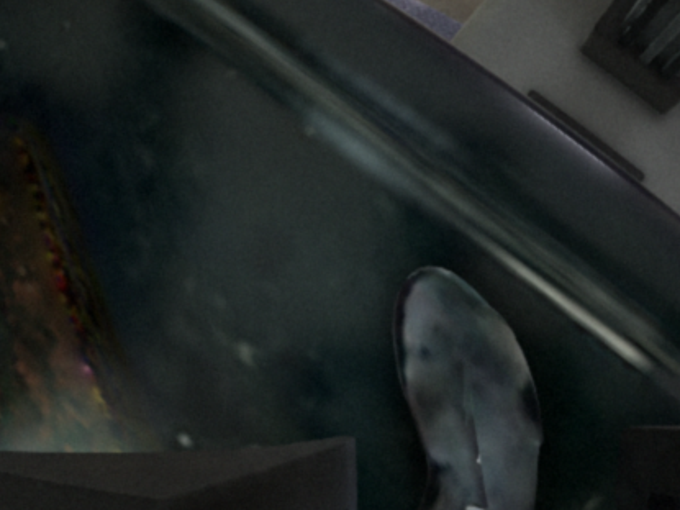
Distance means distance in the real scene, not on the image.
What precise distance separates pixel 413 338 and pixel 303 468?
0.157 feet

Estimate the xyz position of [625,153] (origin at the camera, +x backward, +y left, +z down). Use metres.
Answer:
(-0.755, -0.389, -0.137)

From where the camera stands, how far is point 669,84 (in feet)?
2.22

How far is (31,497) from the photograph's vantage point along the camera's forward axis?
0.081ft

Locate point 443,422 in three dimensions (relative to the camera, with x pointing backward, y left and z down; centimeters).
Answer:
(-9.5, -1.6, 2.7)

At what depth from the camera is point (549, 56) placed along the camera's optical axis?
77.6 centimetres

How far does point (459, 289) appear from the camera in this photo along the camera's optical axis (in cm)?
10.0

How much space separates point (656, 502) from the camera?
3.10 inches

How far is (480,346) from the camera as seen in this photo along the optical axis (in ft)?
0.31

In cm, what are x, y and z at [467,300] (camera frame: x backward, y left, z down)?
(-9.8, -2.1, 0.8)

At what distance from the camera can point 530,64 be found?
2.553 feet

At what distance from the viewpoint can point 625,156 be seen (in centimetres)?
75.5

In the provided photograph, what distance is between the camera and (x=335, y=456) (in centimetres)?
7.1
